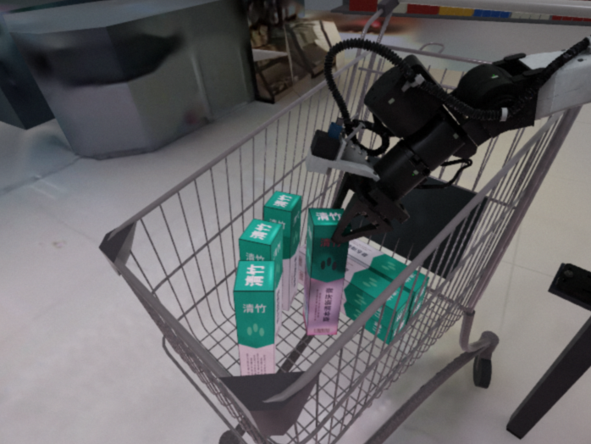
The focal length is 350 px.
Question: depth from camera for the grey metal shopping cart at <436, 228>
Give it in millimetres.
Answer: 690

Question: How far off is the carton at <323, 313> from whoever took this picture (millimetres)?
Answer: 560

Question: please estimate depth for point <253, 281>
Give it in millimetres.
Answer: 409

